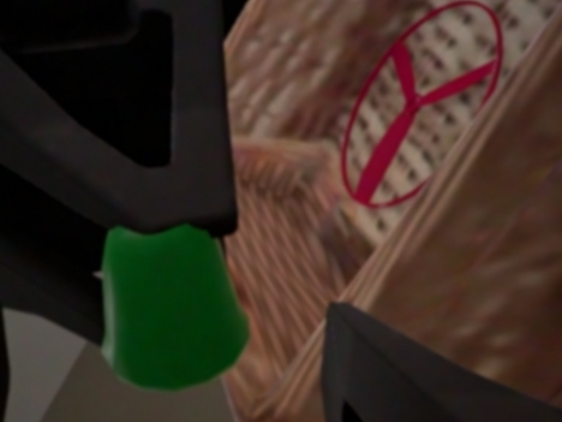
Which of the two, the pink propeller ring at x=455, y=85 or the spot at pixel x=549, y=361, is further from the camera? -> the pink propeller ring at x=455, y=85
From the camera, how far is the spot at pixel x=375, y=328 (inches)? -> around 3.7 in
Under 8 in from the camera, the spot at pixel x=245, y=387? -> no
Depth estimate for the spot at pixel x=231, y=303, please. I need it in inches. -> around 4.6 in
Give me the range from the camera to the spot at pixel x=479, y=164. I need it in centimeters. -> around 23.5 cm
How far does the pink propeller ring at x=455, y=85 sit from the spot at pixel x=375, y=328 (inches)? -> around 13.9 in
